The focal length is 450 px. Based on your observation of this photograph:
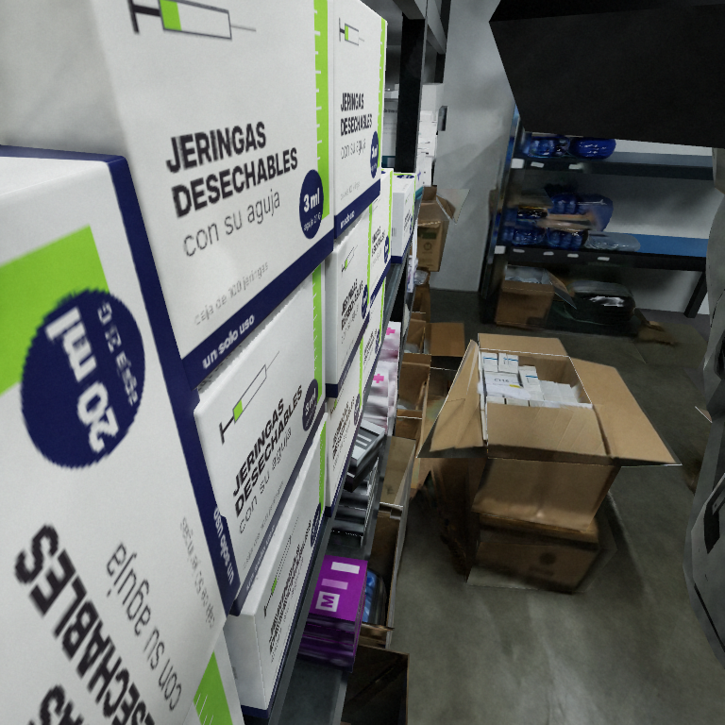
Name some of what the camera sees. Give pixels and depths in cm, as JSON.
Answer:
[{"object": "open brown carton", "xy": [514, 460], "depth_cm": 142.2}]

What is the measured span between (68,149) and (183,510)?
0.14 meters

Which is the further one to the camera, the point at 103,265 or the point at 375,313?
the point at 375,313

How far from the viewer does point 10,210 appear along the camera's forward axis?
0.324 feet

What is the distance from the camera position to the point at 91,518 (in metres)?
0.13

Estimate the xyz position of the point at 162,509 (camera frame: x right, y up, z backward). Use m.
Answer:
(-0.075, -0.055, -0.170)

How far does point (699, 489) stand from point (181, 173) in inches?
9.44

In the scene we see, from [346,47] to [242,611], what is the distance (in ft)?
1.21

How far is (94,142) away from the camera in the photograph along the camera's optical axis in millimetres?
137

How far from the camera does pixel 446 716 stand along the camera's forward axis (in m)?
1.40

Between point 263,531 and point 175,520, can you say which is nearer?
point 175,520

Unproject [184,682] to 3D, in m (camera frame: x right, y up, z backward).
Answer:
(-0.078, -0.141, -0.199)

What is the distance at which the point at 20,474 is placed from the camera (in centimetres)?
10.6

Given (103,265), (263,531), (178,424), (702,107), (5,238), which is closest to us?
(702,107)

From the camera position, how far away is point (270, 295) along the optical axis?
245 millimetres

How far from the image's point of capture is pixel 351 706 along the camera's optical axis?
1.28 metres

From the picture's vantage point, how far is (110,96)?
12.8cm

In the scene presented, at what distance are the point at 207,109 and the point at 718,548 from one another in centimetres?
22.9
